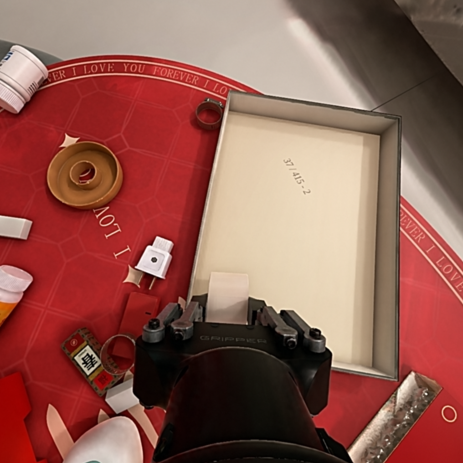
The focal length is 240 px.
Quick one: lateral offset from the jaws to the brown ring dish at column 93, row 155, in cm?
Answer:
left: 16.9
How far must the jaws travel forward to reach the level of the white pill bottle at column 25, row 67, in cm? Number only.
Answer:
7.7
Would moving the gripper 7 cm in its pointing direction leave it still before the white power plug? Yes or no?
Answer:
No
